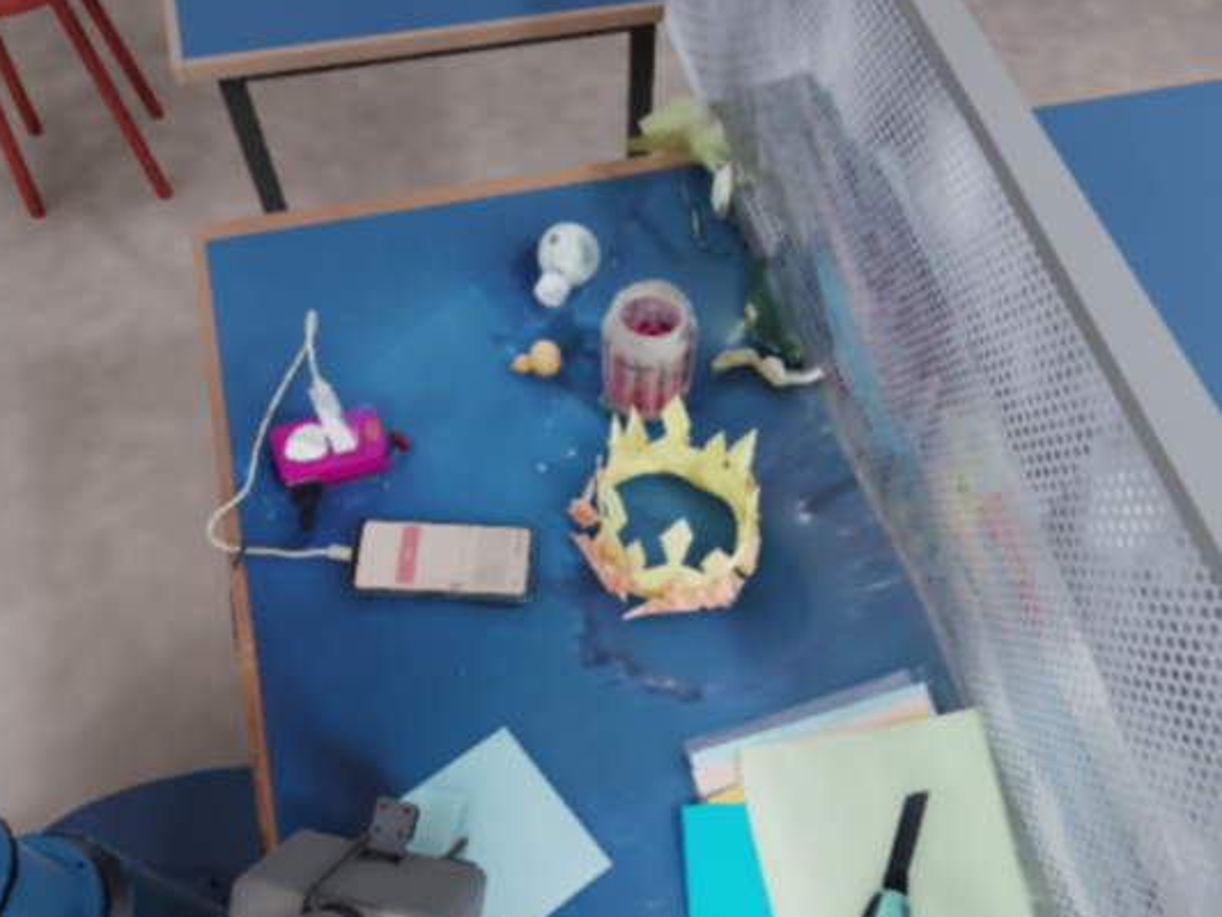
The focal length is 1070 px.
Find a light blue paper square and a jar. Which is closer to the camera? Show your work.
Light blue paper square: pixel (520, 856), depth ≈ 85.2 cm
Jar: pixel (648, 378), depth ≈ 98.5 cm
Comparison: 85.2 < 98.5
Closer to the camera: light blue paper square
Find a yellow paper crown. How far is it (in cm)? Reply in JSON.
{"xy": [720, 578], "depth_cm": 92.9}
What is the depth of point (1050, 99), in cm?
131.2
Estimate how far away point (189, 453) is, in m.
1.891
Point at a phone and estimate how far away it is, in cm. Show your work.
Pixel: (504, 555)
Edge pixels: (351, 555), (530, 563)
Size in the image = √((530 − 351)² + (563 − 555)²) = 179 px
Real size ≈ 16.0 cm
Distance from the camera = focal length × real size ÷ size in the image = 1070 × 16.0 ÷ 179 = 95.6 cm
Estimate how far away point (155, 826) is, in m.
1.311
